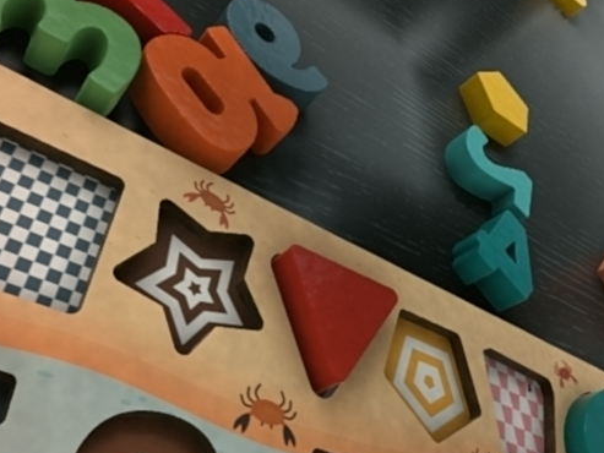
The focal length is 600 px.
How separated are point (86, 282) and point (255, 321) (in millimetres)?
39

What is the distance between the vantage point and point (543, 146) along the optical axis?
1.006 ft

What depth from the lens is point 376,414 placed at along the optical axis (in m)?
0.146

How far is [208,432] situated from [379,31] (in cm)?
19.2

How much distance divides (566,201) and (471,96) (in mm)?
74

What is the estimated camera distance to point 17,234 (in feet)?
0.394

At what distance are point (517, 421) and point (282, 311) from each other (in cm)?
9.2

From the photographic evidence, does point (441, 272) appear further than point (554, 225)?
No

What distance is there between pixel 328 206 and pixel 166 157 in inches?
2.22

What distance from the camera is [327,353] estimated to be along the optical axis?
13.7cm

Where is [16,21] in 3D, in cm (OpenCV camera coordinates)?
(-6.7, -4.8, 14.3)

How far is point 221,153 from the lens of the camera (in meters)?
0.151

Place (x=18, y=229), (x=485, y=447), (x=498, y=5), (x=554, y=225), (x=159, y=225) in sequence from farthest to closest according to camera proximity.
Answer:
(x=498, y=5)
(x=554, y=225)
(x=485, y=447)
(x=159, y=225)
(x=18, y=229)

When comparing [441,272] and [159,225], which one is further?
[441,272]

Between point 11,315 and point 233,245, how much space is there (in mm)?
56

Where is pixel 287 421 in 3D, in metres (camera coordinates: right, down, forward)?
(-0.003, 0.042, 0.131)

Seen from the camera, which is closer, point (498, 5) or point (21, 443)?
point (21, 443)

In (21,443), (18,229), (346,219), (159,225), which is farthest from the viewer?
(346,219)

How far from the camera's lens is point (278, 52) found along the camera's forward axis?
0.184 metres

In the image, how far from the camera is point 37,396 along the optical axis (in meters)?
0.104

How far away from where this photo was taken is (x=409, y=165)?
221 millimetres

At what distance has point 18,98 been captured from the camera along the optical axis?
0.129 meters

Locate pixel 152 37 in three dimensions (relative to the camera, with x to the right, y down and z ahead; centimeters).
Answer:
(-3.9, -4.9, 15.9)
